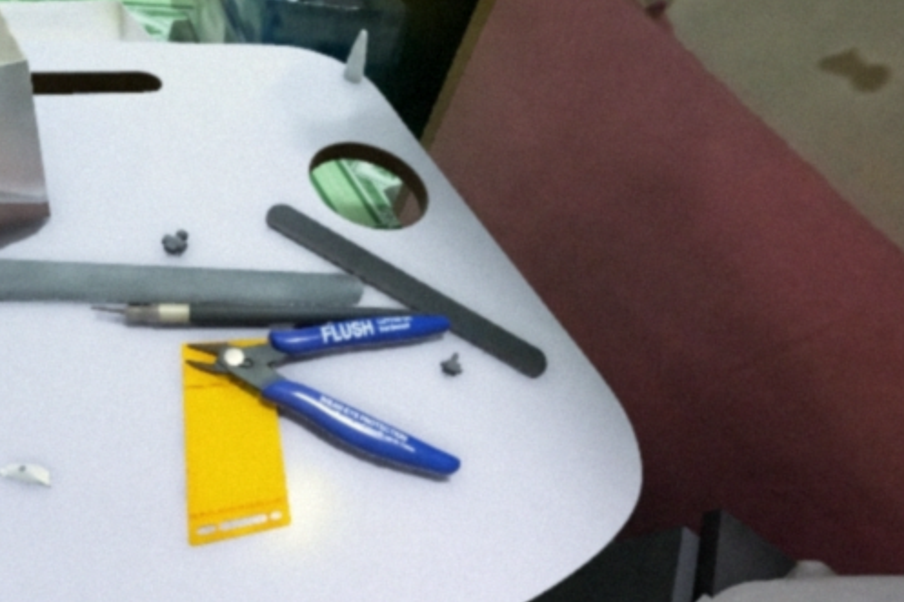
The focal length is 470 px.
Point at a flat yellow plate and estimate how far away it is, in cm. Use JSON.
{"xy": [235, 450], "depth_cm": 18.8}
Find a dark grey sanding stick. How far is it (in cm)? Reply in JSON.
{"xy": [379, 275], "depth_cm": 26.0}
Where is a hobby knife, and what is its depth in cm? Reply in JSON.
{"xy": [230, 311], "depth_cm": 21.2}
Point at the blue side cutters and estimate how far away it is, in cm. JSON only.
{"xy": [428, 459], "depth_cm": 20.2}
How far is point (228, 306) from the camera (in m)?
0.213
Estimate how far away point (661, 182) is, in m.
0.377
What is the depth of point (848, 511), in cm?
33.6
